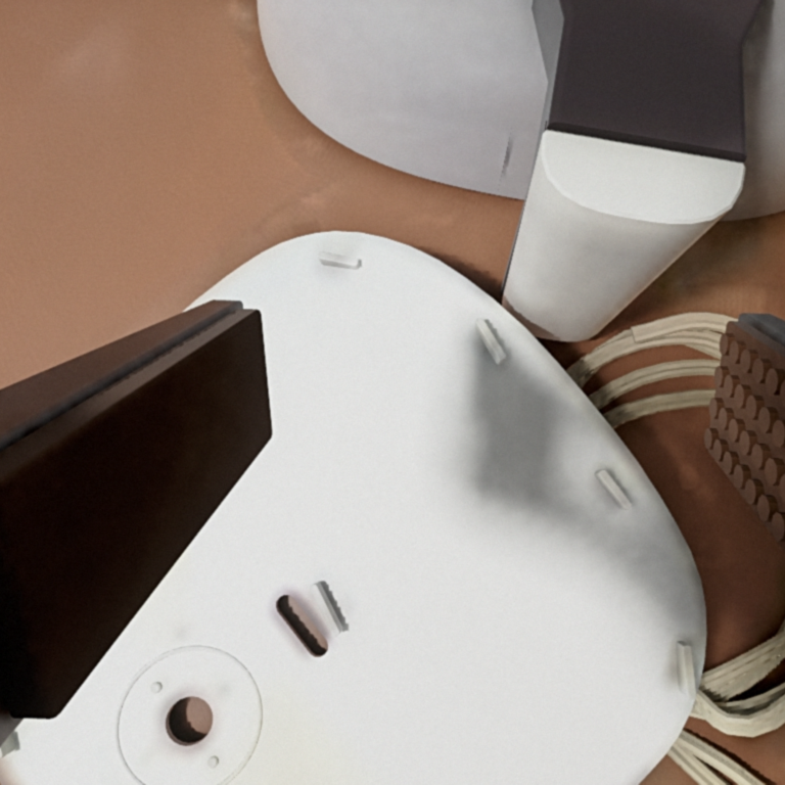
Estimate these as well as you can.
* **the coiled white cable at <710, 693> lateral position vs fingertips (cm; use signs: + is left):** -6.8
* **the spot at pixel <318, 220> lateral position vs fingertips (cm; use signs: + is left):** 5.6
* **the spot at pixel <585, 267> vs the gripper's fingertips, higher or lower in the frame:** higher
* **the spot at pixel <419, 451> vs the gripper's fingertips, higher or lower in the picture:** lower
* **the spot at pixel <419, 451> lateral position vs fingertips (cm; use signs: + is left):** 1.9
